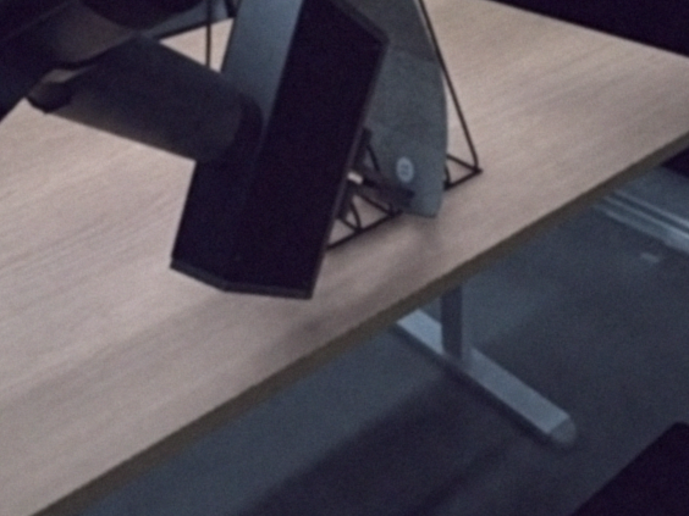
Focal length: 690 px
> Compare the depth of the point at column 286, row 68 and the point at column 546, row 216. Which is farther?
the point at column 546, row 216
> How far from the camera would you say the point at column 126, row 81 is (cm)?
approximately 28.2 cm
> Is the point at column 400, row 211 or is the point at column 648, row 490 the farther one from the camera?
the point at column 648, row 490
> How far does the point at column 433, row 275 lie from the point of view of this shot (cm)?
approximately 47.7 cm
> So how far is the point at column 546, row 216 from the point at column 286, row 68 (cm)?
approximately 25.9 cm
